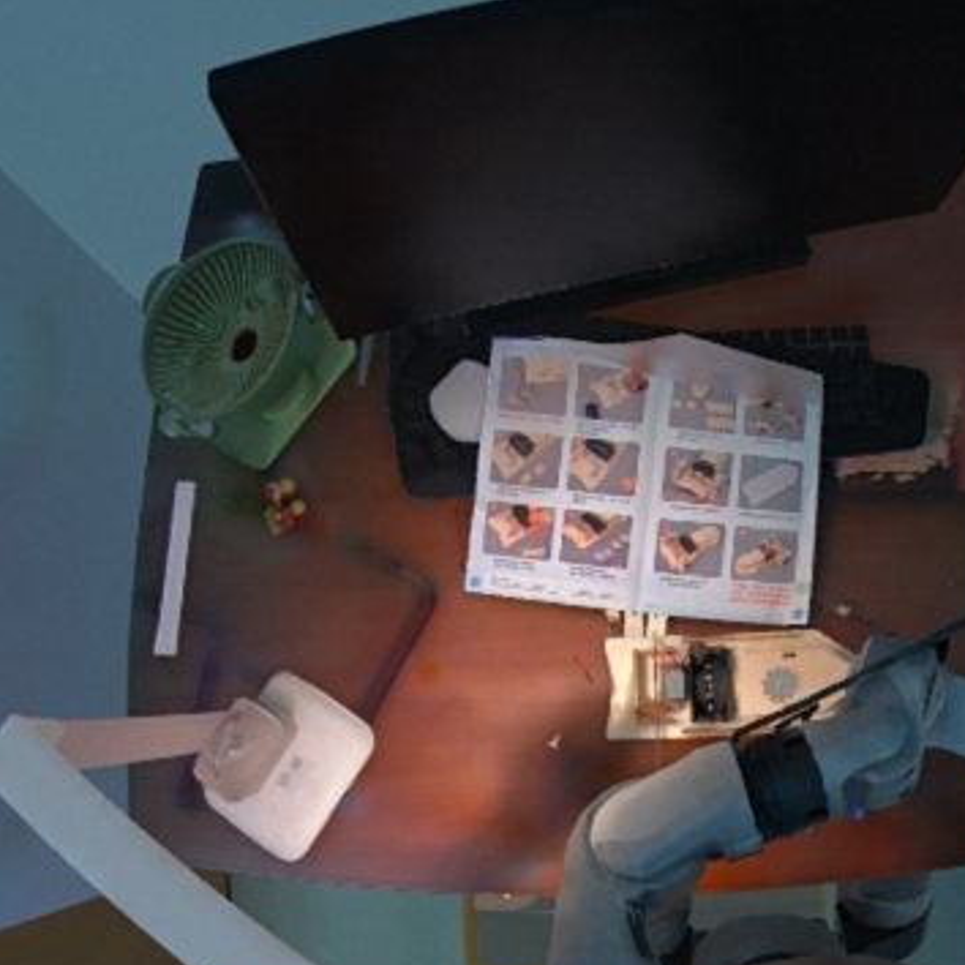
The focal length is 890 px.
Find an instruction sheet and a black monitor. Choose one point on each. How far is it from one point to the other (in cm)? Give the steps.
Instruction sheet: pixel (628, 492), depth ≈ 71.7 cm
Black monitor: pixel (652, 96), depth ≈ 48.0 cm
Offset across the image ≈ 23.8 cm
Depth offset = 71.7 − 48.0 = 23.7 cm
Straight-line distance = √(offset across the image² + depth offset²) = √(23.8² + 23.7²) = 33.6 cm
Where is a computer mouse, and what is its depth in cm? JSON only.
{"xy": [459, 412], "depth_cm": 72.7}
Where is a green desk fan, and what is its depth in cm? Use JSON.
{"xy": [222, 350], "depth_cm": 67.6}
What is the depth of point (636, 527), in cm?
71.6
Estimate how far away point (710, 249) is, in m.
0.69
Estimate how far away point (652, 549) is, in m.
0.71
